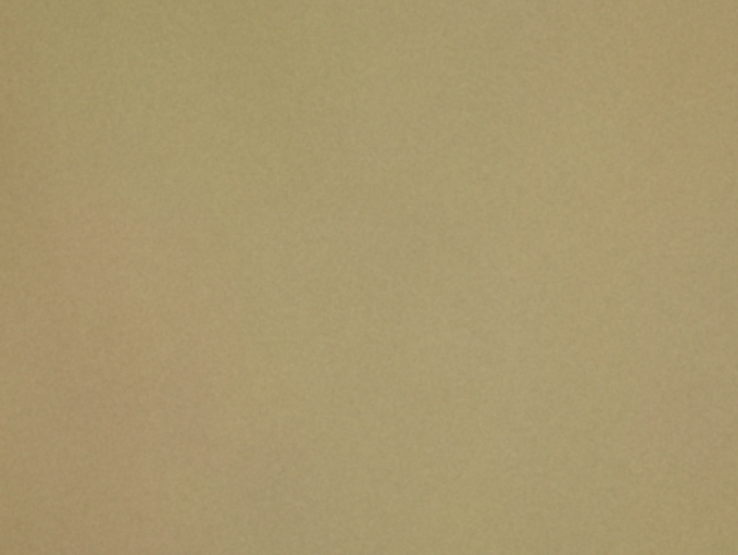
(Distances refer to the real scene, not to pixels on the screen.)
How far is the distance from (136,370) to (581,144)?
0.037 feet

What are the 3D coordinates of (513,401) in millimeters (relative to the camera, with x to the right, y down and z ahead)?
(3, 3, 27)

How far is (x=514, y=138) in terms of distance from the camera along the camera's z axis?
0.026 m

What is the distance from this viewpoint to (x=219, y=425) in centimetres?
2.8

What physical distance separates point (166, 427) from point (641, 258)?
0.011 m

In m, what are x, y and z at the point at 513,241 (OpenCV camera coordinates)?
(0.003, -0.001, 0.026)

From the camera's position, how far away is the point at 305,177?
0.027 meters

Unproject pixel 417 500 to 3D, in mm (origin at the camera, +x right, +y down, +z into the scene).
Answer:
(1, 5, 27)

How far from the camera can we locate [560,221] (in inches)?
1.03

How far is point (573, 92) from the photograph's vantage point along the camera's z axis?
1.01 inches

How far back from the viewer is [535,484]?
27 millimetres

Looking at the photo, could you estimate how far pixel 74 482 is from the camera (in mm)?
29

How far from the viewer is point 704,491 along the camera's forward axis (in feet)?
0.091

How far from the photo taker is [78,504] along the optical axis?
1.16 inches
